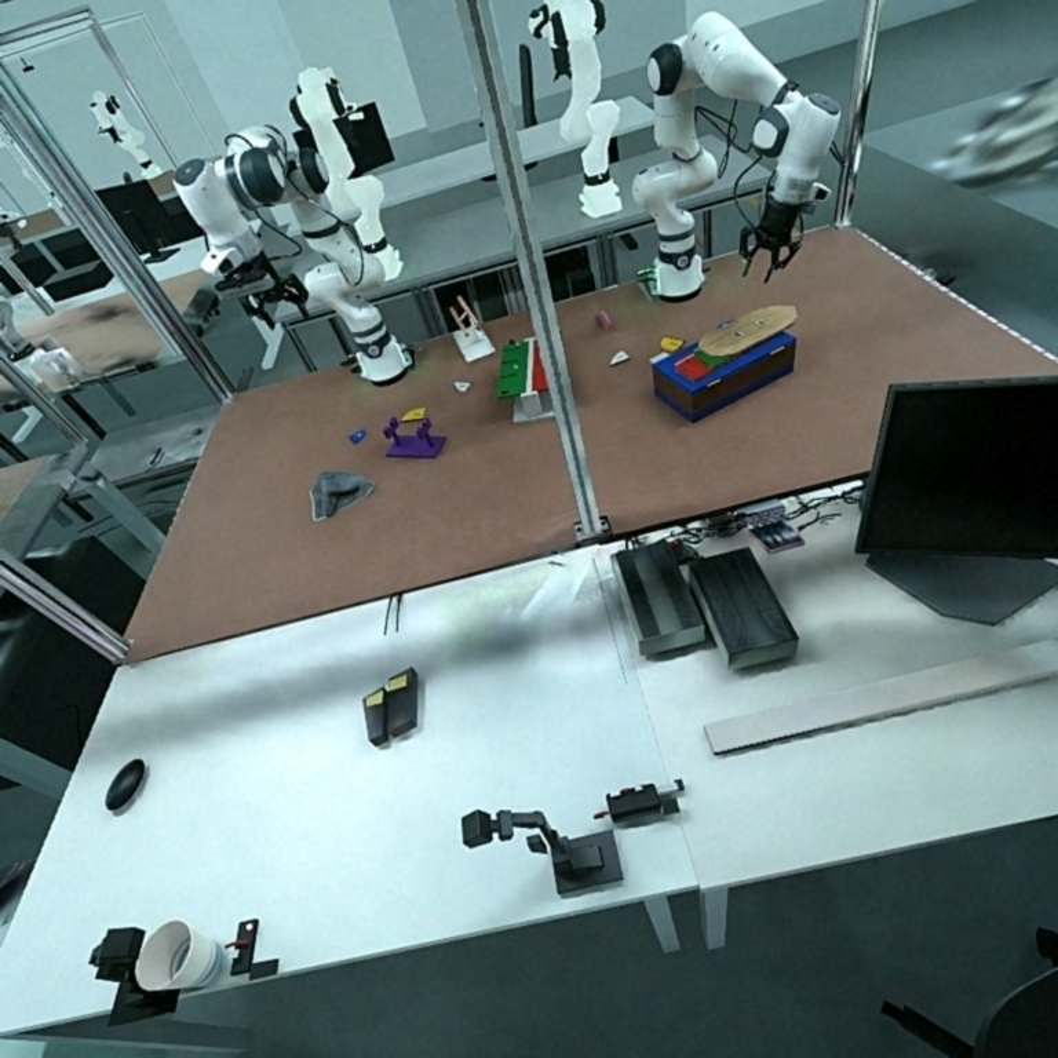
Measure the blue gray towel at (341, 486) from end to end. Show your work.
True span: about 17.0 cm
Edge pixels: (312, 500), (363, 477)
Span in pixels = sqrt((363 - 312)^2 + (500 - 477)^2) = 56 px
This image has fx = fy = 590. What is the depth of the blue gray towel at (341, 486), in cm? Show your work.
Distance = focal length * true span / span in pixels = 590 * 17.0 / 56 = 179.1 cm
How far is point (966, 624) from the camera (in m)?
1.044
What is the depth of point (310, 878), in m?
1.007
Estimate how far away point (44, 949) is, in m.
1.028
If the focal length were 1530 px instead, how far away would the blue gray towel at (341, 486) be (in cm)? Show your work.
Distance = focal length * true span / span in pixels = 1530 * 17.0 / 56 = 464.5 cm
